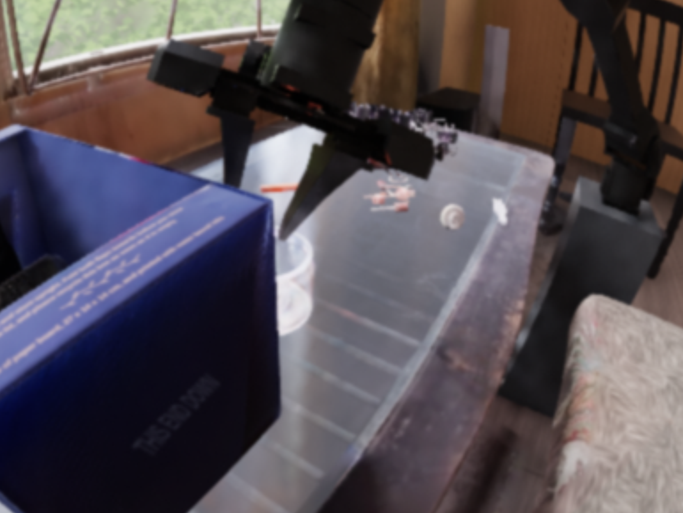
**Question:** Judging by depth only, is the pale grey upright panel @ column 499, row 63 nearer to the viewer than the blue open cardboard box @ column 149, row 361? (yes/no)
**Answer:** no

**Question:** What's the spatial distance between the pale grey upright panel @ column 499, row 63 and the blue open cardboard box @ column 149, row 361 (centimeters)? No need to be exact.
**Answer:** Roughly 144 cm in a straight line.

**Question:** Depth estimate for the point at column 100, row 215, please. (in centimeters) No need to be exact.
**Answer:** Maybe 24 cm.

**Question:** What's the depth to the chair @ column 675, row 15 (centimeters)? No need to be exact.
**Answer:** I'd estimate 107 cm.

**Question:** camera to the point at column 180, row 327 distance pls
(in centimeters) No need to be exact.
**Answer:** 13 cm from the camera.

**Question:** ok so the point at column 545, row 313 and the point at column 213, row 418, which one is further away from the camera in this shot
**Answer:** My answer is the point at column 545, row 313.

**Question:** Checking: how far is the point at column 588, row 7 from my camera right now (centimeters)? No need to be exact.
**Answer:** 33 cm from the camera.

